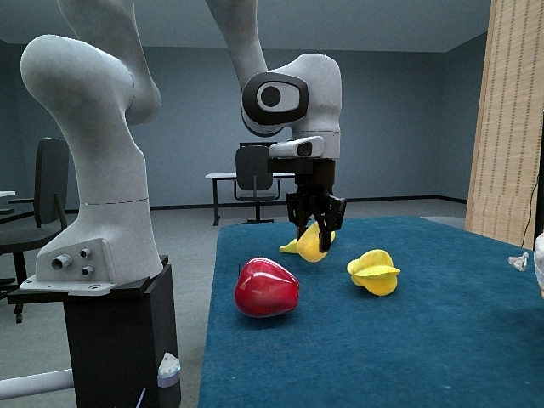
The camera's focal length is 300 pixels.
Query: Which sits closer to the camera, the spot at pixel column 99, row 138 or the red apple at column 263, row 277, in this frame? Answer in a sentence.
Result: Between the spot at pixel column 99, row 138 and the red apple at column 263, row 277, the one that comes first in depth is the red apple at column 263, row 277.
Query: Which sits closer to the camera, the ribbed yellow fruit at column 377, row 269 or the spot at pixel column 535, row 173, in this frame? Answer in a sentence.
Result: Between the ribbed yellow fruit at column 377, row 269 and the spot at pixel column 535, row 173, the one that comes first in depth is the ribbed yellow fruit at column 377, row 269.
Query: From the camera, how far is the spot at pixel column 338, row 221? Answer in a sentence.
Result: From the lens, the spot at pixel column 338, row 221 is about 53.2 cm away.
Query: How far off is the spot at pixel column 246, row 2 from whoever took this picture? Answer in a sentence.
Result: The spot at pixel column 246, row 2 sits 51.1 cm from the camera.
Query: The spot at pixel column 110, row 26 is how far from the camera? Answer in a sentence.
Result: From the viewpoint of this photo, the spot at pixel column 110, row 26 is 48.4 cm away.
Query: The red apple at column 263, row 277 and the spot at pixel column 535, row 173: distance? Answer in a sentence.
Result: The spot at pixel column 535, row 173 lies at a distance from the red apple at column 263, row 277 of about 134.7 cm.
